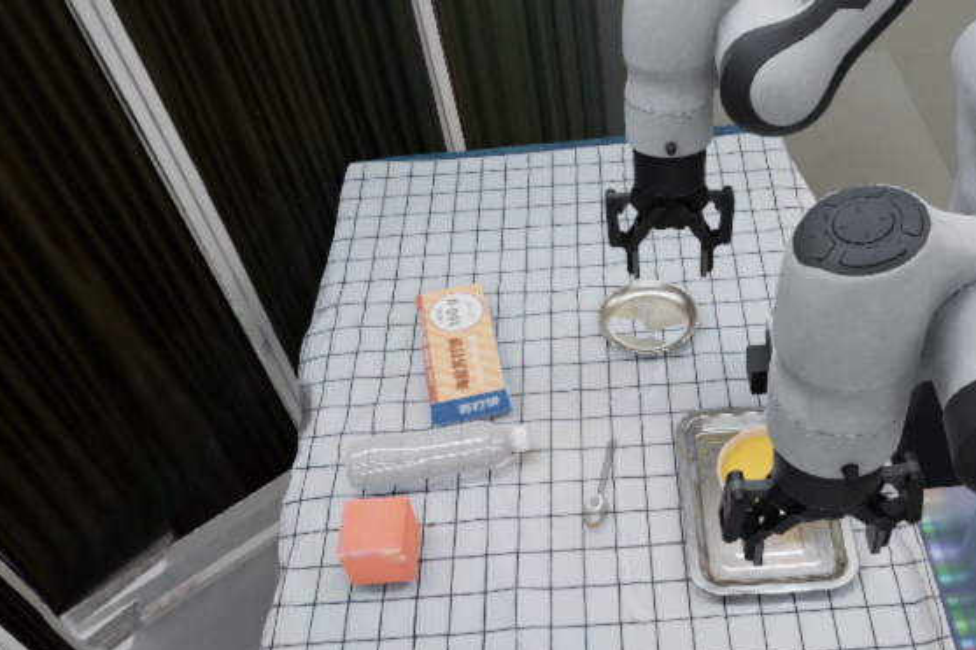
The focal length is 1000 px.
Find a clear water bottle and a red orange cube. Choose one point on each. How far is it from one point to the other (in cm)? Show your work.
Clear water bottle: at (486, 451), depth ≈ 117.4 cm
Red orange cube: at (379, 549), depth ≈ 107.2 cm
Difference across the image ≈ 14.0 cm
Depth difference = 117.4 - 107.2 = 10.2 cm
Distance = √(difference across the image² + depth difference²) = √(14.0² + 10.2²) = 17.3 cm
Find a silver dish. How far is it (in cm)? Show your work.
Pixel: (659, 309)
Edges: (597, 317), (699, 317)
Size in the image = 699 - 597 = 102 px
Real size ≈ 13.9 cm
Distance from the camera = focal length · real size / size in the image = 1000 · 13.9 / 102 = 136.3 cm
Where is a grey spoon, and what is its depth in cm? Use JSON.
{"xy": [600, 500], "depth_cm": 117.6}
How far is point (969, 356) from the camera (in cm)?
52.5
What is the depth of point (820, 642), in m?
1.052
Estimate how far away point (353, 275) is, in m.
1.451
